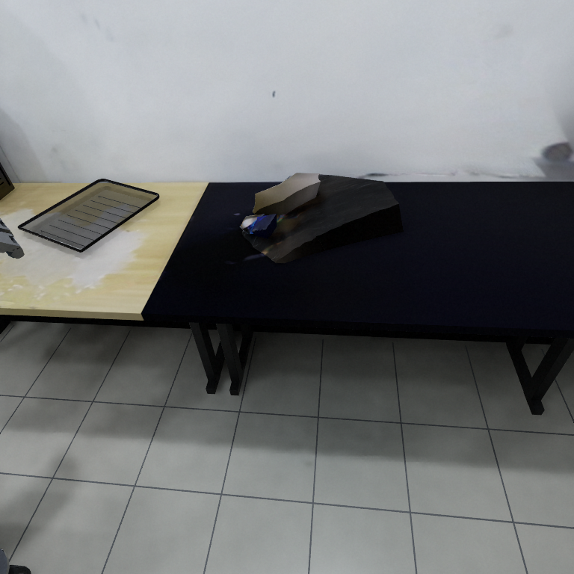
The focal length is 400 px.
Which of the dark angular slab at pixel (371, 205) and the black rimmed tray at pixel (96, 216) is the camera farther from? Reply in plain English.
As for the dark angular slab at pixel (371, 205) and the black rimmed tray at pixel (96, 216), the farther away is the black rimmed tray.

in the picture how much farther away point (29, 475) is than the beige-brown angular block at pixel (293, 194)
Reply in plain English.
Along the optical axis, point (29, 475) lies beyond the beige-brown angular block at pixel (293, 194) by 356 millimeters.

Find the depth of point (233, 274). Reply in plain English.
From the lens, point (233, 274) is about 993 millimeters away.

